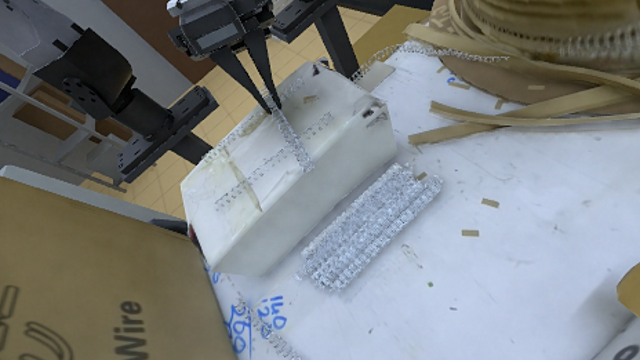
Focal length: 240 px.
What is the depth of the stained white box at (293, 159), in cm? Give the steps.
Physical size ≈ 26.3 cm
Edge pixels: (197, 249), (368, 91)
Size in the image = √((368 − 197)² + (249 − 91)²) = 233 px
Depth = focal length × physical size ÷ size in the image = 240 × 26.3 ÷ 233 = 27.1 cm
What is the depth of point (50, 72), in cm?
29.9
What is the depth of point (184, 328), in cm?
26.3
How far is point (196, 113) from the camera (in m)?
0.419
